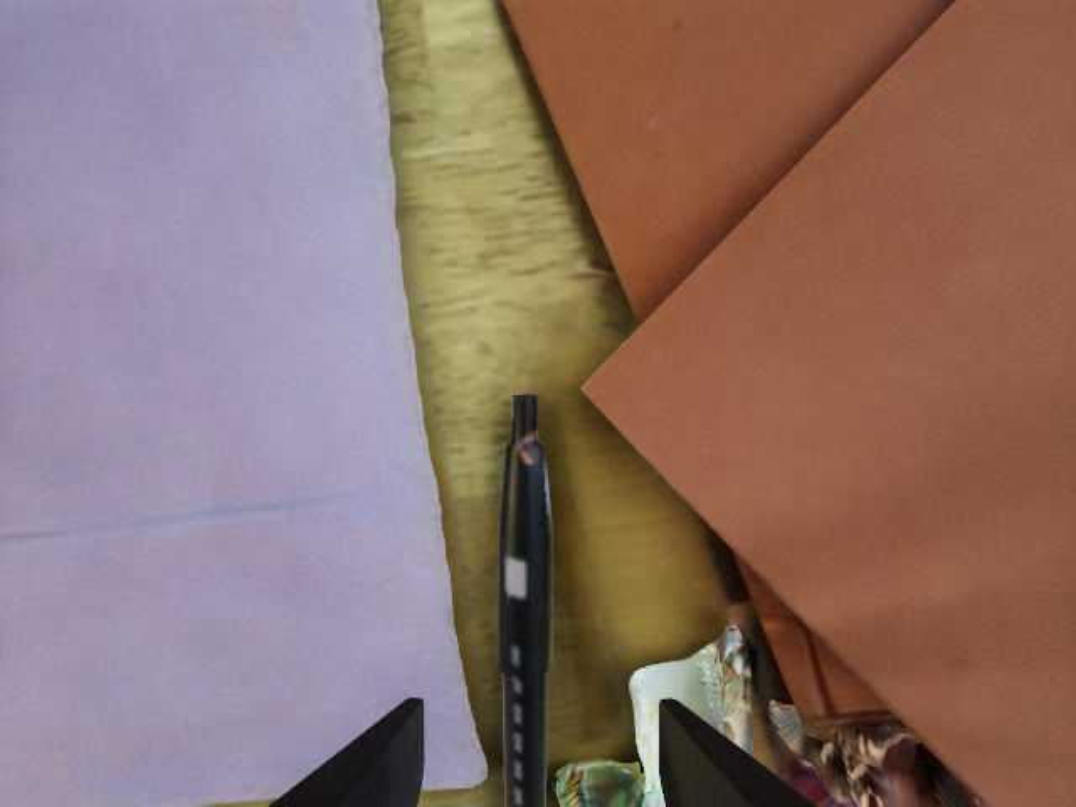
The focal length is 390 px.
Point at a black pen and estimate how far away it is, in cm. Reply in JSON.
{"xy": [516, 601], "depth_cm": 8.5}
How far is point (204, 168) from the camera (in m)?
0.084
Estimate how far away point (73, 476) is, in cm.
9.1
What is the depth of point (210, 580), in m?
0.093
